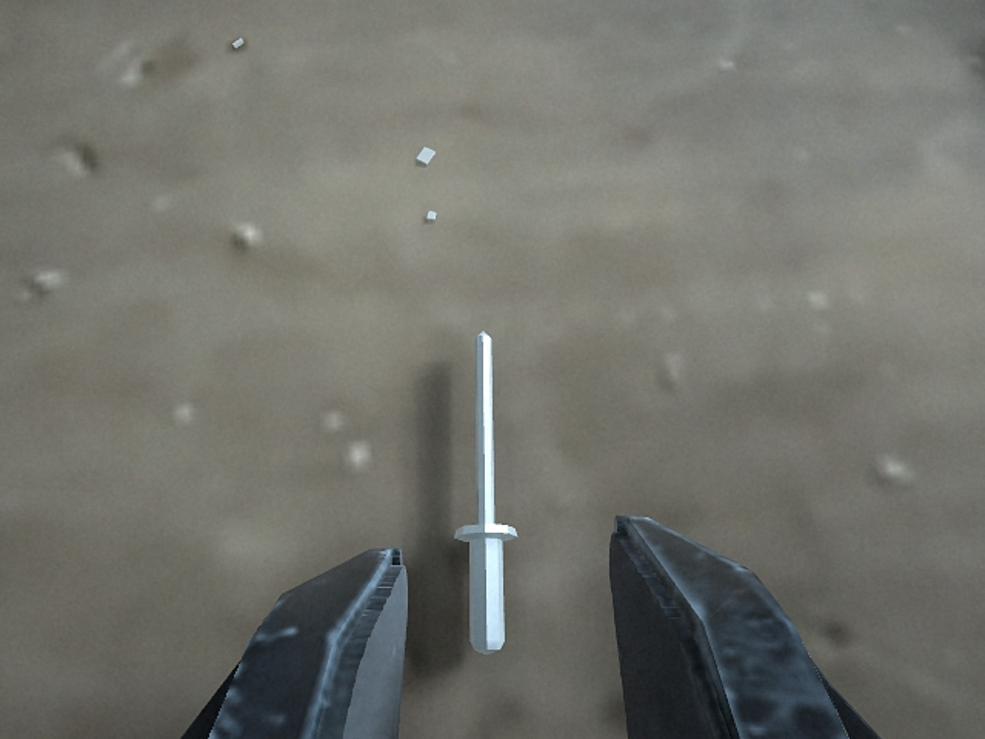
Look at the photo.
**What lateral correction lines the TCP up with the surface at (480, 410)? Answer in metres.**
left: 0.003 m

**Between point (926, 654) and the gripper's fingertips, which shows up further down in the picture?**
point (926, 654)

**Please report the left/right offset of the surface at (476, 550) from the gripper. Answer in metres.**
left: 0.003 m

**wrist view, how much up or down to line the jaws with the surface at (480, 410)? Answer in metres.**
up: 0.008 m

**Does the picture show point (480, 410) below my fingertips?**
no

